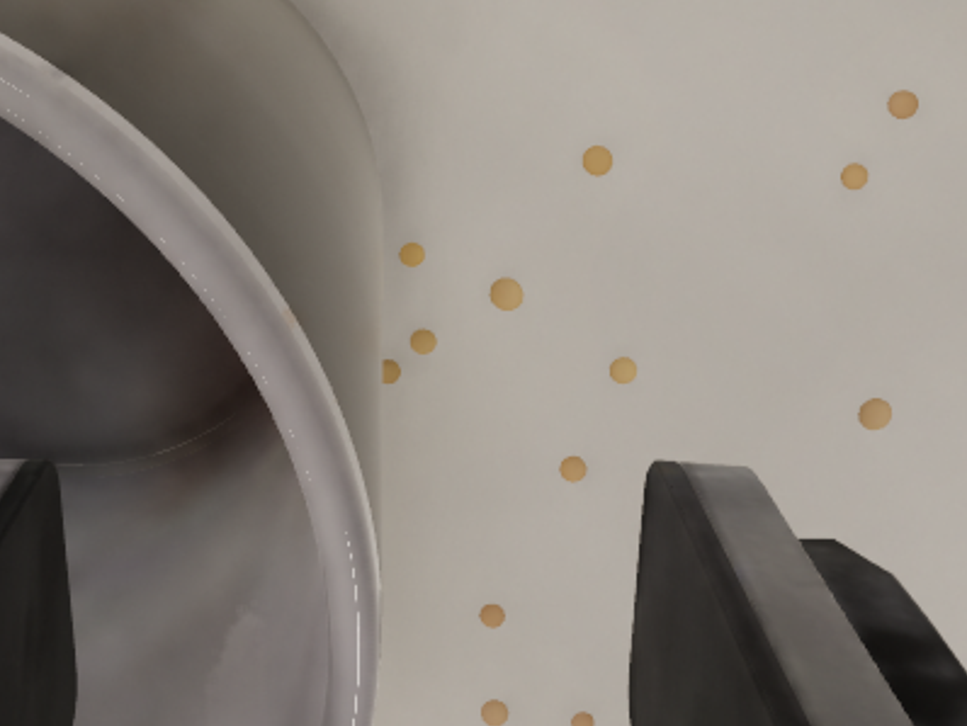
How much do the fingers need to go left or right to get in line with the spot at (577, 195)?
I'd say 2.9 centimetres right.

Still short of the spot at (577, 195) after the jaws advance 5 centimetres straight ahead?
Yep

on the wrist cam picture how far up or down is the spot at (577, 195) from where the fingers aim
Move 0.3 centimetres up.

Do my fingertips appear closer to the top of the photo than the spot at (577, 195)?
Nope.

